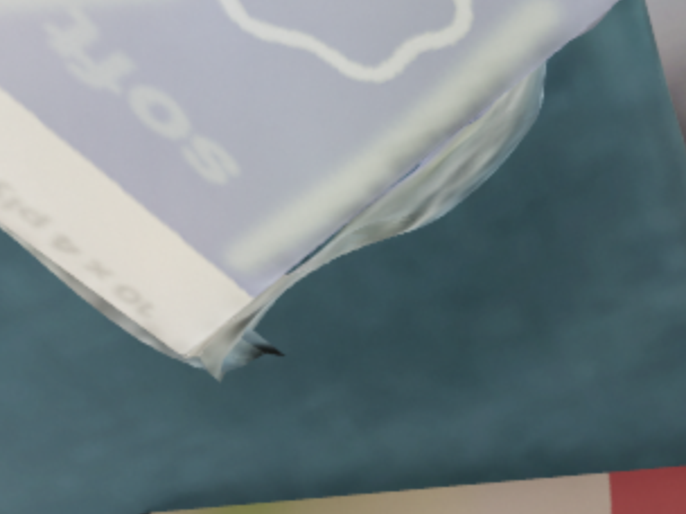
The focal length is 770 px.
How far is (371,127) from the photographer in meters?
0.088

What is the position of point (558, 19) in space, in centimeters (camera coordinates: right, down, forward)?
(2.3, -2.5, 8.0)

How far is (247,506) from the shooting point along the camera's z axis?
0.644 feet

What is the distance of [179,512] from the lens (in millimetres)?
197

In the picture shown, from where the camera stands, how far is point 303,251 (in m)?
0.097

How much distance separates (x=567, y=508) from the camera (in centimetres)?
18.4

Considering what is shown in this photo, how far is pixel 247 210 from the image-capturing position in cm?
9.4

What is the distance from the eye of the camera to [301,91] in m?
0.085

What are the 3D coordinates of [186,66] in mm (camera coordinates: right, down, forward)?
(-16, -20, 84)

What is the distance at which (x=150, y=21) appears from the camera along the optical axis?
8.2 cm

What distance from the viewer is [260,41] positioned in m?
0.083
